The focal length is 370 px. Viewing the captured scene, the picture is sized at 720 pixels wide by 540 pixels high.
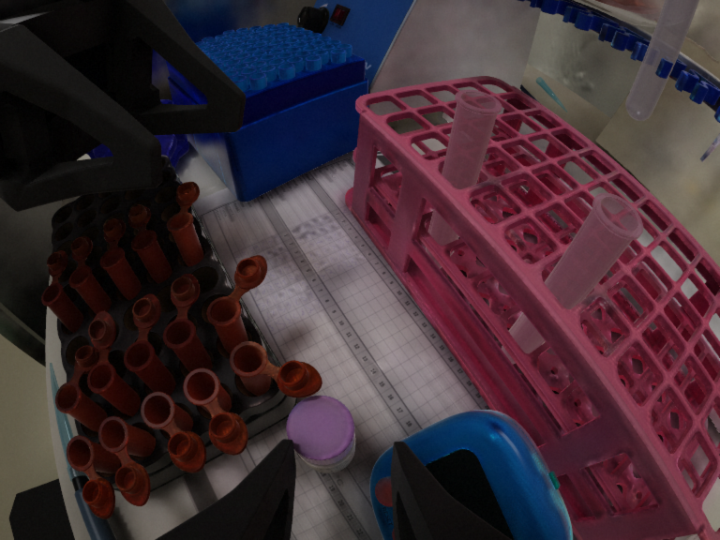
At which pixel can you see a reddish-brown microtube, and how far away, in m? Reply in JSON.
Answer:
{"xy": [61, 306], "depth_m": 0.127}

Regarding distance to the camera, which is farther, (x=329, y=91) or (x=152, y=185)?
(x=329, y=91)

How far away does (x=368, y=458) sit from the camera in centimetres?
13.6

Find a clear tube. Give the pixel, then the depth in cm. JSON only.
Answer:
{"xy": [667, 37], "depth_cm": 9.9}

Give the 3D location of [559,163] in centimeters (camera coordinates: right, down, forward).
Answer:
(9.4, -5.0, 15.1)

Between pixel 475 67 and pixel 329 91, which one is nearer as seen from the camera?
pixel 329 91

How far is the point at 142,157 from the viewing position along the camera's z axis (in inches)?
3.22

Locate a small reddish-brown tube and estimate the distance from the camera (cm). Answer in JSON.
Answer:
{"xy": [100, 461], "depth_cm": 9.4}

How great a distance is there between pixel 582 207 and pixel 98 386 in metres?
0.248

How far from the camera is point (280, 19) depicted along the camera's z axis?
1.047ft

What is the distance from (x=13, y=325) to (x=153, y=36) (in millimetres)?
579

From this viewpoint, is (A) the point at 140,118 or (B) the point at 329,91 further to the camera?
(B) the point at 329,91

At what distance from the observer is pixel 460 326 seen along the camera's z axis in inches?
6.59

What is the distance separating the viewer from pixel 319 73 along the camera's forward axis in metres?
0.194

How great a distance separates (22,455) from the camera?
0.807 meters

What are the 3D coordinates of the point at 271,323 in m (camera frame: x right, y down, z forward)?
(-0.043, 0.026, 0.172)

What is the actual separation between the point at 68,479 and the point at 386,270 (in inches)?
7.79

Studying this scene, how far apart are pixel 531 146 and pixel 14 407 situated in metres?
1.714

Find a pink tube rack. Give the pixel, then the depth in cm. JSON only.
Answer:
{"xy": [407, 217], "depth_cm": 16.0}

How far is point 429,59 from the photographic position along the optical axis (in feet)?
0.752

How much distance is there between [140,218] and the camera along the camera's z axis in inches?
5.89
